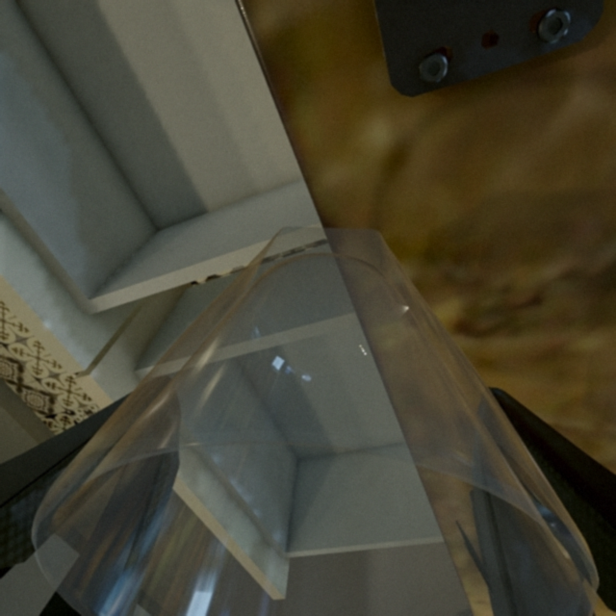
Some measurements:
Estimate the camera's range to point (446, 247).
~21.3 cm

Nearer to camera: point (489, 292), or point (106, 285)?
point (489, 292)

Estimate the distance between the camera and point (451, 138).
~18.4 cm

How far away from the viewer does point (58, 613) sit?
~7.4 cm

Point (459, 2) — depth?
~13.4 cm

Tell me the distance from the viewpoint to point (358, 103).
~18.0 cm

